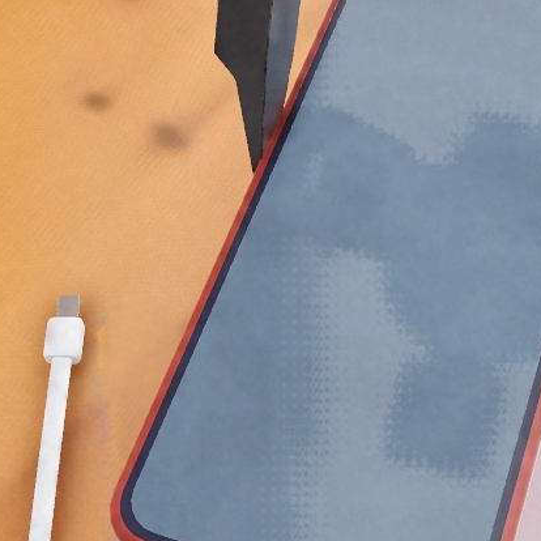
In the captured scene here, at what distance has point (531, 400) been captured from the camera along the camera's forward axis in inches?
9.05

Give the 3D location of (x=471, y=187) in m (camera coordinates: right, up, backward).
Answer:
(0.045, 0.018, -0.260)

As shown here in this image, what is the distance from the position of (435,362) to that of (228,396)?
43mm

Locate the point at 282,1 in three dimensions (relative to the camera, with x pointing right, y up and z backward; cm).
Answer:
(0.3, 5.8, -25.5)

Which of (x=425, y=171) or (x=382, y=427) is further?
(x=425, y=171)

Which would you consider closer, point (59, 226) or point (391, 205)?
point (391, 205)

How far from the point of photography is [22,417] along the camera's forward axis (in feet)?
1.073

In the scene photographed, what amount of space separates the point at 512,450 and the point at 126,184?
0.603ft

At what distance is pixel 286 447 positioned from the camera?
22.8 centimetres

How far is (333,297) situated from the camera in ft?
0.809

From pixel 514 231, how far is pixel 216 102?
15.9 centimetres

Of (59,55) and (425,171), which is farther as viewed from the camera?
(59,55)

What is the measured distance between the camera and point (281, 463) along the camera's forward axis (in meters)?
0.226

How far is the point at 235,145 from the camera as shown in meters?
0.377

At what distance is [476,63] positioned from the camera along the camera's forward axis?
0.280 meters

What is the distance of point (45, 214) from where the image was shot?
36.4 cm

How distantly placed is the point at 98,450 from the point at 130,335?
37 millimetres
